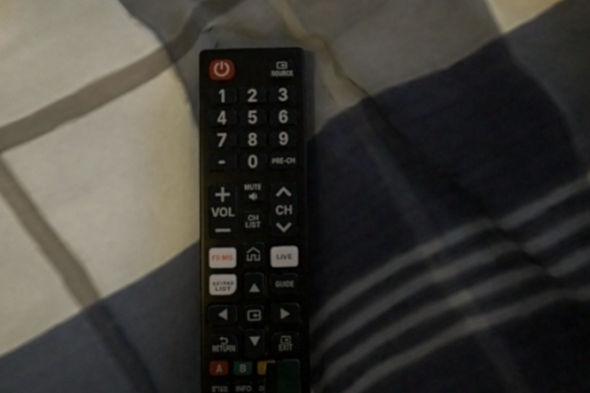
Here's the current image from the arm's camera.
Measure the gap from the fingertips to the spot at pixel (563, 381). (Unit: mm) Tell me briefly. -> Estimated at 97 mm.
